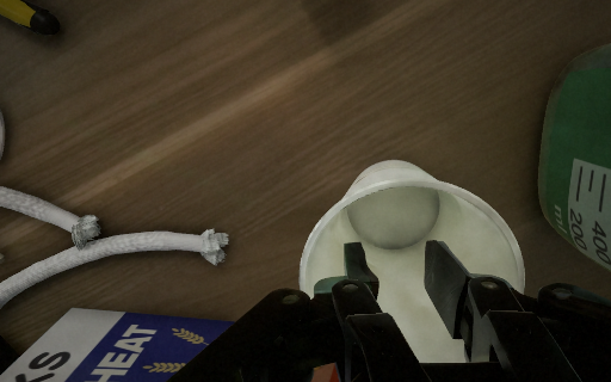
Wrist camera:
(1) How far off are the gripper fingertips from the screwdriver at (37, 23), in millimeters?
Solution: approx. 246mm
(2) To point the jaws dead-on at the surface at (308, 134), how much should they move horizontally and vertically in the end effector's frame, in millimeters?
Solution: left 37mm, up 42mm
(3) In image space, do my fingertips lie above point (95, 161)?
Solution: no
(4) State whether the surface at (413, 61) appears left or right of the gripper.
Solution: right
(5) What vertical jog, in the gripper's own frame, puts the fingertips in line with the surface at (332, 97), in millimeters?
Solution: up 65mm
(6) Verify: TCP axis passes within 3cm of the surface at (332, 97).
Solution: no
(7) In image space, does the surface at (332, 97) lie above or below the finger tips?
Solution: above
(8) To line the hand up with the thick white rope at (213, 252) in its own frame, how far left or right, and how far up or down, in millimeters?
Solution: left 102mm, down 38mm
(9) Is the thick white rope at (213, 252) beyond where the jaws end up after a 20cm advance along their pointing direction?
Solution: no
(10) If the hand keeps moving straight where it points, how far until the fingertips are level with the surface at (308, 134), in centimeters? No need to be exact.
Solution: approx. 11cm
